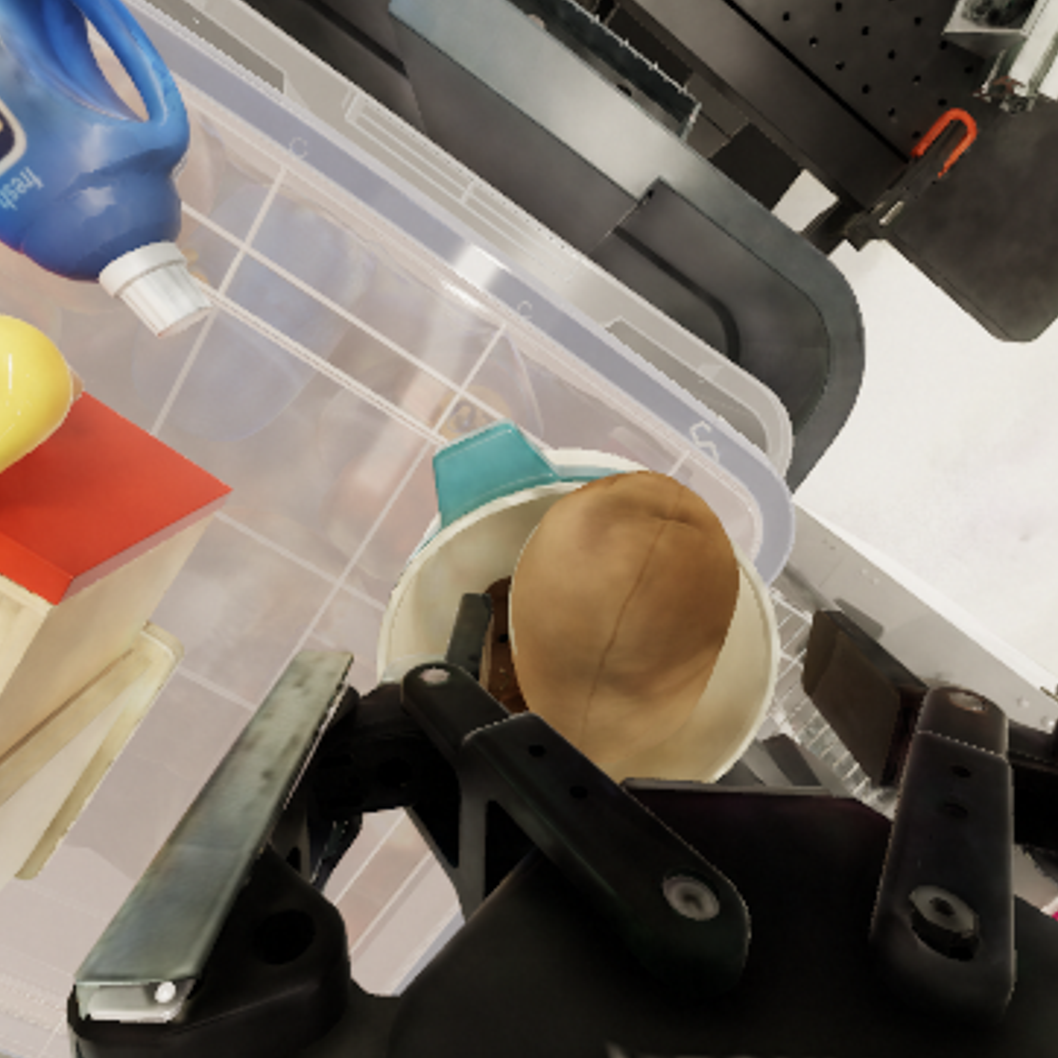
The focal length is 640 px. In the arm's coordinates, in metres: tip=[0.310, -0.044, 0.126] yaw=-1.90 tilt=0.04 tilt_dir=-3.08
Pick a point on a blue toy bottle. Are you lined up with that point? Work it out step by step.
Blue toy bottle: at (13, 45)
Where the gripper would land: (616, 549)
Gap right in the image ~ -0.169 m
Gap up in the image ~ 0.137 m
Image right, in the arm's axes = (cos(yaw), sin(yaw)) = (cos(-1.90), sin(-1.90)) = (-0.323, -0.946)
Image up, in the arm's axes = (-sin(yaw), cos(yaw)) = (0.946, -0.323)
Move = gap right * image right + gap up * image up = -0.169 * (-0.323, -0.946) + 0.137 * (0.946, -0.323) = (0.184, 0.116) m
Target = tip + move = (0.310, -0.044) + (0.184, 0.116) = (0.494, 0.072) m
Distance to move = sqrt(0.184**2 + 0.116**2) = 0.218 m
Lined up (within 0.02 m)? 0.218 >= 0.02, so no
